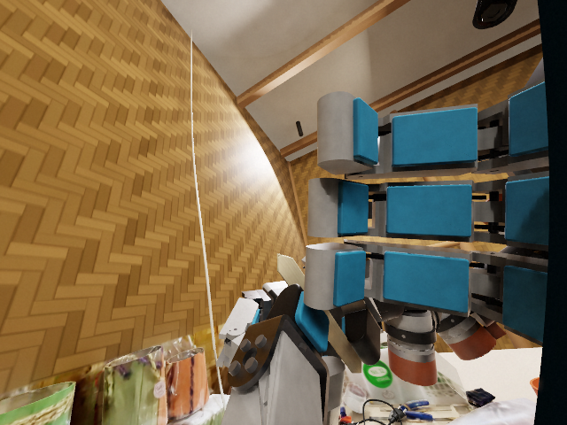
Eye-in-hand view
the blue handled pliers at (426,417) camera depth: 53.7 centimeters
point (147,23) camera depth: 83.4 centimeters
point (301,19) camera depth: 113.8 centimeters
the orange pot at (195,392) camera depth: 41.4 centimeters
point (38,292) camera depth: 34.6 centimeters
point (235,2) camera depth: 102.8 centimeters
